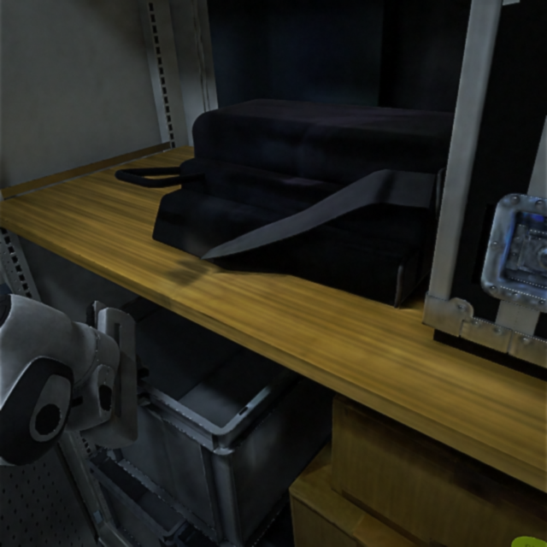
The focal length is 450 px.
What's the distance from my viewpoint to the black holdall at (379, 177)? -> The range from the camera to the black holdall at (379, 177) is 514 mm.
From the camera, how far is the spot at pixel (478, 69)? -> The spot at pixel (478, 69) is at a depth of 349 mm.
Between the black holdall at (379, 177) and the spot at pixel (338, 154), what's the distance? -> The straight-line distance between the black holdall at (379, 177) and the spot at pixel (338, 154) is 111 mm.
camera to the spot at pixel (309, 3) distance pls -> The z-distance from the camera to the spot at pixel (309, 3) is 769 mm.
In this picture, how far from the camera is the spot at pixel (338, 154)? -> The spot at pixel (338, 154) is at a depth of 607 mm.
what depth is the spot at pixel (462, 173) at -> The estimated depth of the spot at pixel (462, 173) from the camera is 390 mm.
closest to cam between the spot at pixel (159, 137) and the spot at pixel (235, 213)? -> Of the spot at pixel (159, 137) and the spot at pixel (235, 213), nearest the camera position is the spot at pixel (235, 213).
